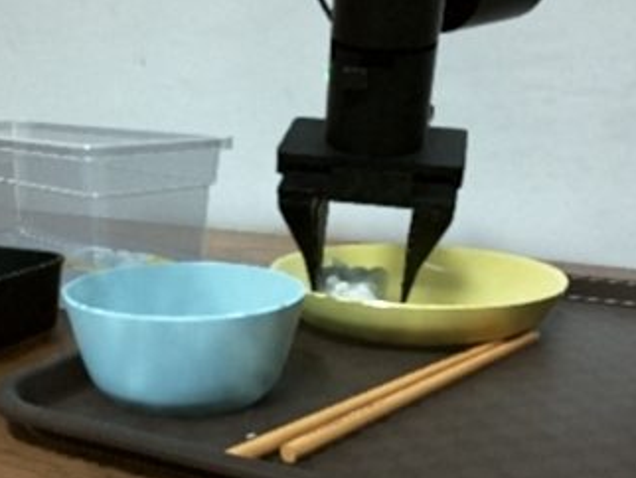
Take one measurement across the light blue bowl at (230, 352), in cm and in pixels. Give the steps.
Physical size ≈ 10.1 cm
Edge pixels: (77, 338), (291, 338)
Apparent size = 291 − 77 = 214 px
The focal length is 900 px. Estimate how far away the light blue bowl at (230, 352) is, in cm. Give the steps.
Distance = focal length × physical size ÷ apparent size = 900 × 10.1 ÷ 214 = 42.5 cm
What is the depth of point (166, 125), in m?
0.946
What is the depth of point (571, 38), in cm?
72.6
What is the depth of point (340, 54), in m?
0.470
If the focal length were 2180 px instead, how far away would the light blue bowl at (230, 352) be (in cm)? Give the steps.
Distance = focal length × physical size ÷ apparent size = 2180 × 10.1 ÷ 214 = 102.9 cm
